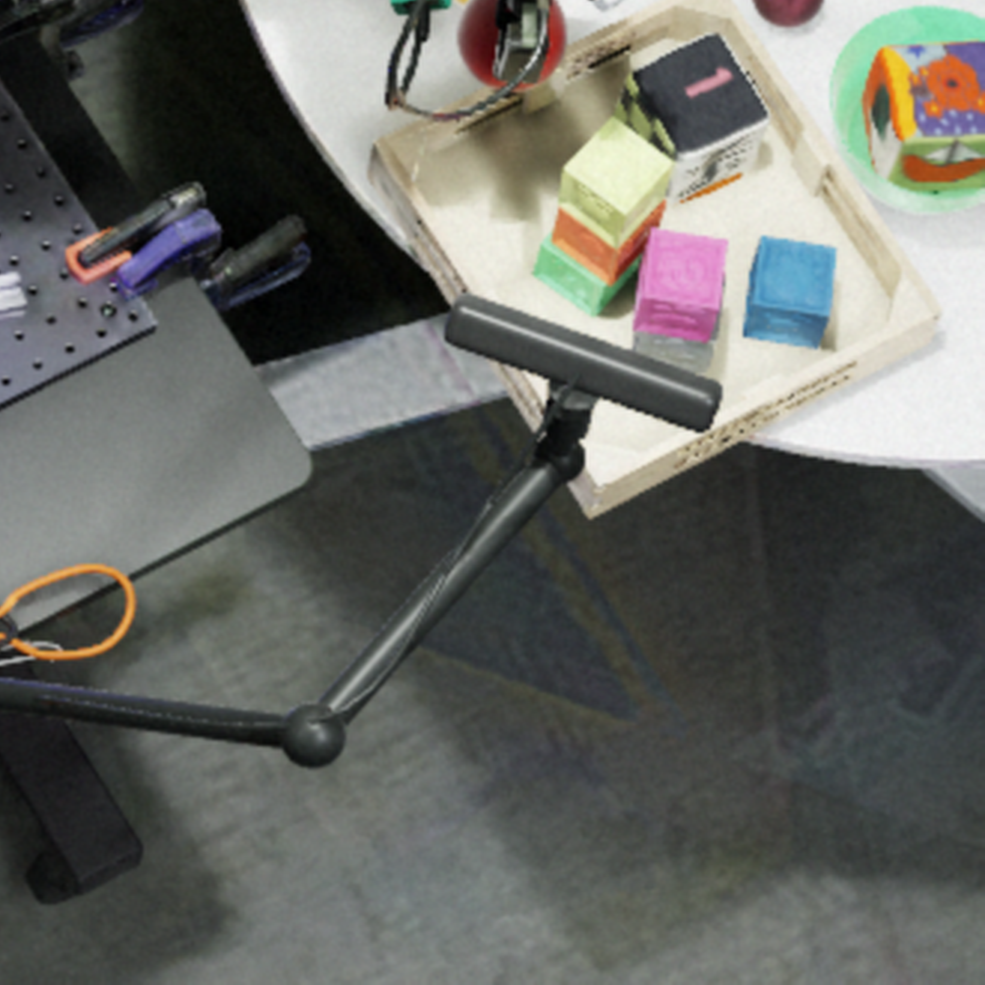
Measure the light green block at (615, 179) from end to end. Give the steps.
Real span ≈ 7.5 cm
Edges: (582, 223), (647, 140)
Apparent span = √((647 − 582)² + (223 − 140)²) = 105 px
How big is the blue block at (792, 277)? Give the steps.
Real span ≈ 7.4 cm
Edges: (782, 343), (798, 242)
Apparent span = √((798 − 782)² + (343 − 242)²) = 102 px
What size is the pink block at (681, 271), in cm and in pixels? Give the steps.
Real span ≈ 7.4 cm
Edges: (671, 336), (688, 233)
Apparent span = √((688 − 671)² + (336 − 233)²) = 104 px
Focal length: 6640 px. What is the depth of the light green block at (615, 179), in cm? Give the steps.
Depth = focal length × real span ÷ apparent span = 6640 × 7.5 ÷ 105 = 474.3 cm
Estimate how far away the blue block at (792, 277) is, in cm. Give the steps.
Depth = focal length × real span ÷ apparent span = 6640 × 7.4 ÷ 102 = 481.7 cm
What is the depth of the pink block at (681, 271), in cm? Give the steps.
Depth = focal length × real span ÷ apparent span = 6640 × 7.4 ÷ 104 = 472.5 cm
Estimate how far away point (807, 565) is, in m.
5.373
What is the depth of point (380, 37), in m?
4.713
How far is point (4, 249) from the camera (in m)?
4.595
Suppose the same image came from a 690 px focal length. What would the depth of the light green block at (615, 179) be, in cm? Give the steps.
Depth = focal length × real span ÷ apparent span = 690 × 7.5 ÷ 105 = 49.3 cm
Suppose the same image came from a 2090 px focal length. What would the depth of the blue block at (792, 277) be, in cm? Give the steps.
Depth = focal length × real span ÷ apparent span = 2090 × 7.4 ÷ 102 = 151.6 cm
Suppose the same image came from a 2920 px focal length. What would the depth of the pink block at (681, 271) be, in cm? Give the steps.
Depth = focal length × real span ÷ apparent span = 2920 × 7.4 ÷ 104 = 207.8 cm
